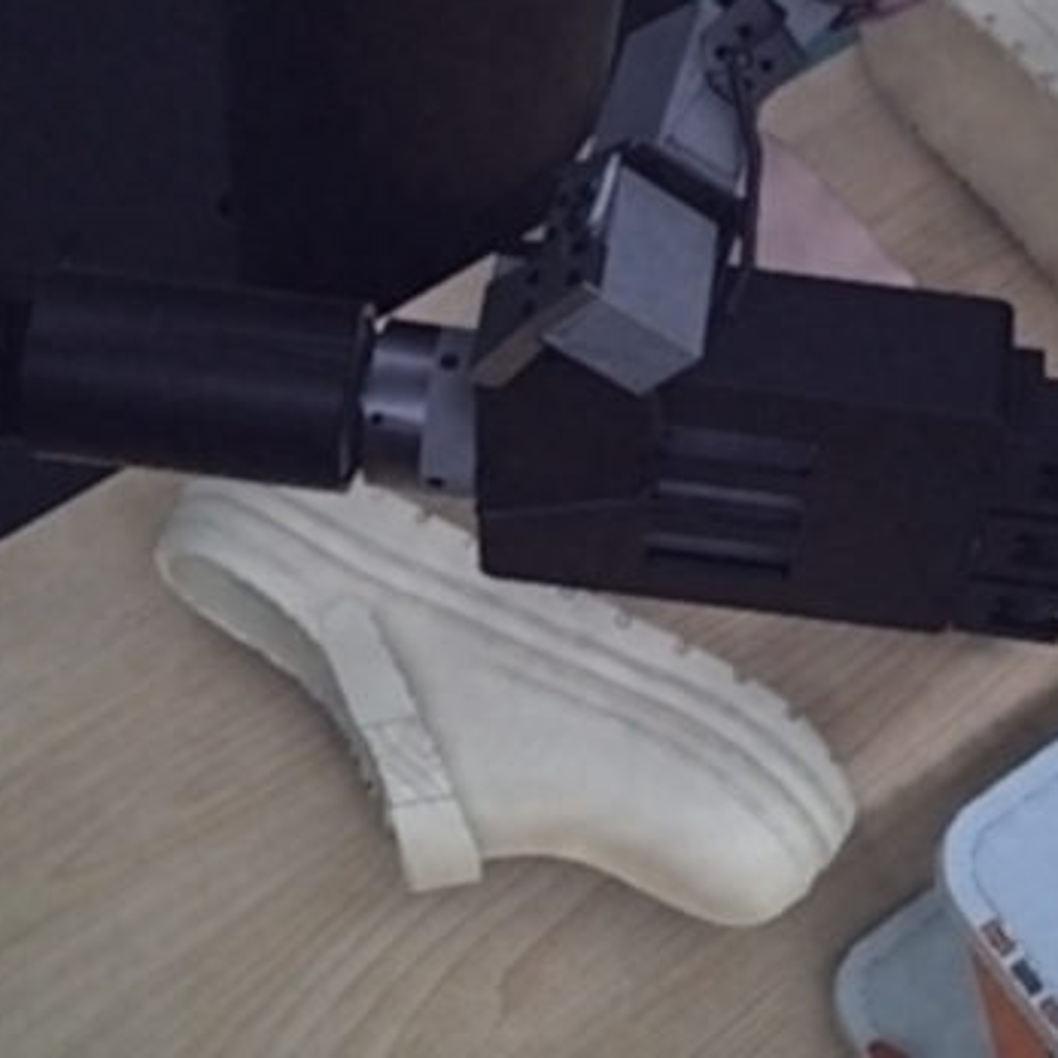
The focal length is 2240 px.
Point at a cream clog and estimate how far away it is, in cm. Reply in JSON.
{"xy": [399, 636], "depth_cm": 75.0}
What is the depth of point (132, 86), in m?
1.234
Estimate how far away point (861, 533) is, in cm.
58.2
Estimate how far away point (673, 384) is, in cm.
53.8
